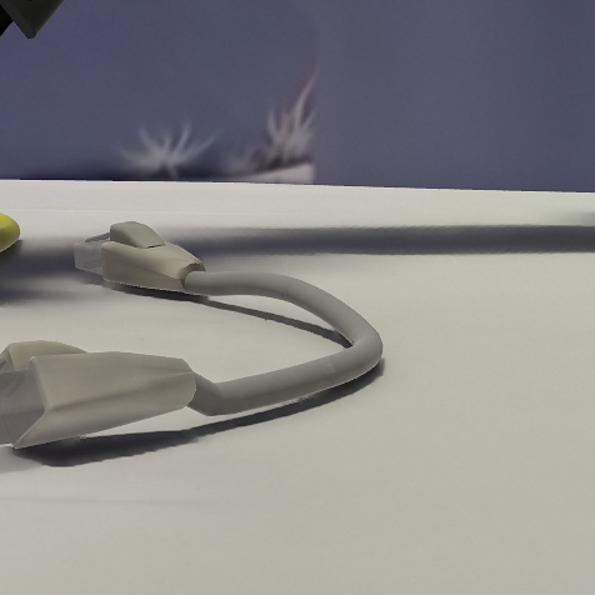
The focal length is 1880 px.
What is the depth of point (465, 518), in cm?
25.1
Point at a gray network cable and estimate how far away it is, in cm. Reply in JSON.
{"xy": [233, 283], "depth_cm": 42.5}
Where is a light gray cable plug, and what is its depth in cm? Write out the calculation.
Location: (64, 385)
Edge pixels: (43, 340), (62, 438)
Apparent size = √((62 - 43)² + (438 - 340)²) = 100 px
Physical size ≈ 1.6 cm
Distance from the camera = focal length × physical size / apparent size = 1880 × 1.6 / 100 = 30.1 cm
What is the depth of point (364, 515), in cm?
25.1
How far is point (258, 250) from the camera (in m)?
0.541
